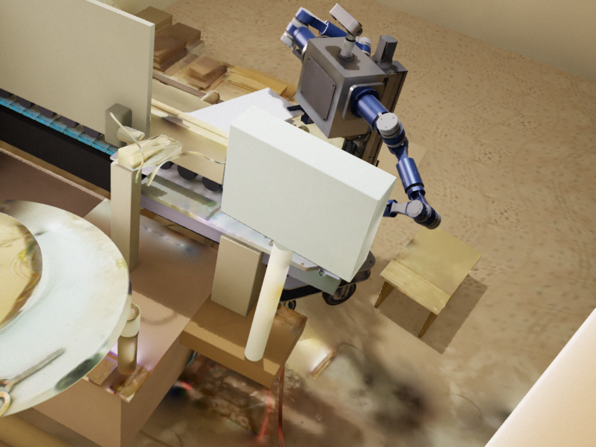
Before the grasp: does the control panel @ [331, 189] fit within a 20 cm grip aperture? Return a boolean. false
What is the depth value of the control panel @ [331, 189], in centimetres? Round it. approximately 158 cm
